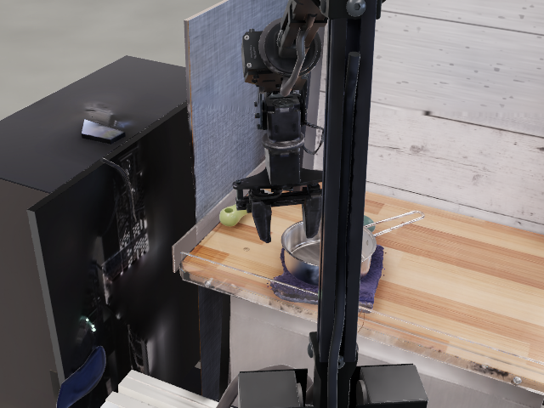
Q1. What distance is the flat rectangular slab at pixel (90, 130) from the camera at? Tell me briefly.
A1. About 95.4 cm.

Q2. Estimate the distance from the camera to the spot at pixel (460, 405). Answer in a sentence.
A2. That's 68.8 cm.

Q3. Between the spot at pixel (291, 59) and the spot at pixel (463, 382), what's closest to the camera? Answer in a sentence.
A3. The spot at pixel (291, 59) is in front.

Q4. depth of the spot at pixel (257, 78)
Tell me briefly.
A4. Approximately 54.5 cm.

